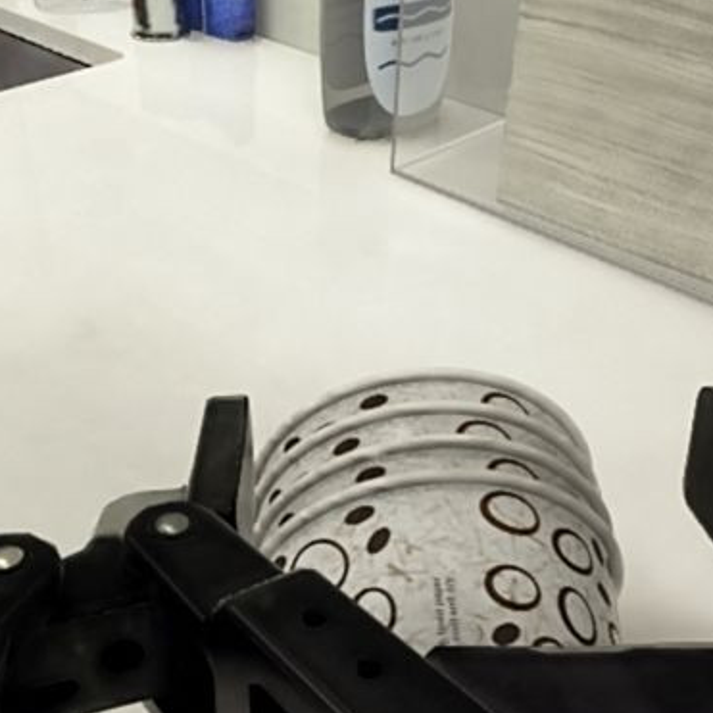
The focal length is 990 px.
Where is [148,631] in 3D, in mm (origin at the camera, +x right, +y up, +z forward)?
(-25, -33, 115)

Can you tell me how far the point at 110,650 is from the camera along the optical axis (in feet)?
0.373

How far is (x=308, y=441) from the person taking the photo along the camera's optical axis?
225 mm

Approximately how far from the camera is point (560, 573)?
0.198 m

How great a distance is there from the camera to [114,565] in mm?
119

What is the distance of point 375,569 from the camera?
0.635 feet

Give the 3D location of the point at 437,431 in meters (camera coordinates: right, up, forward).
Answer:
(0.018, -0.017, 0.218)

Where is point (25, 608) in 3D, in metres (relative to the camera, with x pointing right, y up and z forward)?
(-0.035, -0.027, 0.103)

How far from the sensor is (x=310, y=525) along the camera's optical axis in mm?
210

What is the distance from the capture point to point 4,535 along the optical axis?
11.4 centimetres

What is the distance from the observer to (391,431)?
21.9 centimetres

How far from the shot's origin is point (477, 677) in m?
0.097
